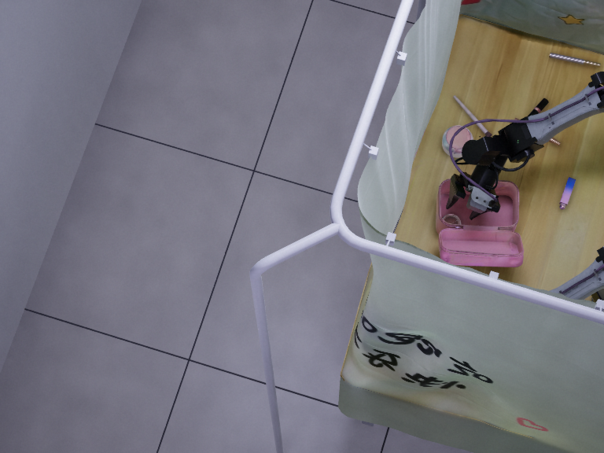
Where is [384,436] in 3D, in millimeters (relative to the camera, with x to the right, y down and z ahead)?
(231, 592, 4358)

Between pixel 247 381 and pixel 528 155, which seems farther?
pixel 247 381

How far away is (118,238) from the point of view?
4539 millimetres

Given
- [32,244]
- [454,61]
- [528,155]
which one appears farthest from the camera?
[32,244]

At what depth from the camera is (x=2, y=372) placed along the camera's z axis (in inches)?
174.12

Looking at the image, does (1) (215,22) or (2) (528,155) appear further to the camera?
(1) (215,22)

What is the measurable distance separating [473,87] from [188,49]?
116.1 cm

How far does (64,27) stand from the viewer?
403.8cm

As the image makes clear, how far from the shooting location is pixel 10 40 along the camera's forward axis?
3.642 meters

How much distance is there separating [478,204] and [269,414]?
115.3 cm

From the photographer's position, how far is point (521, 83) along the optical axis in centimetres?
387.6

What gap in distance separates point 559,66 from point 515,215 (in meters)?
0.441

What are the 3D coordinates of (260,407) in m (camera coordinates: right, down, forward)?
(-0.117, 0.513, 4.386)

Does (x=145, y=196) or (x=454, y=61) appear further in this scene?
(x=145, y=196)

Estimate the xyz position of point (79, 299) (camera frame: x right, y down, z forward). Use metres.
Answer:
(-0.646, 0.211, 4.485)

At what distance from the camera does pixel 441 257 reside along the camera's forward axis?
11.737 feet

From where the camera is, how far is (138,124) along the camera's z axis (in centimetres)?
464.5

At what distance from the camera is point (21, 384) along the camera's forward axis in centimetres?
441.1

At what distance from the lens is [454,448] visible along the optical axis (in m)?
4.347

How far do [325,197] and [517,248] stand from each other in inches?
40.60

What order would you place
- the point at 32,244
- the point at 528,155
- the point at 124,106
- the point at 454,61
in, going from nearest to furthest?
the point at 528,155
the point at 454,61
the point at 32,244
the point at 124,106

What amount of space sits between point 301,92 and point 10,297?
1074 millimetres

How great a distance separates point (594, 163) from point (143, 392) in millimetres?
1452
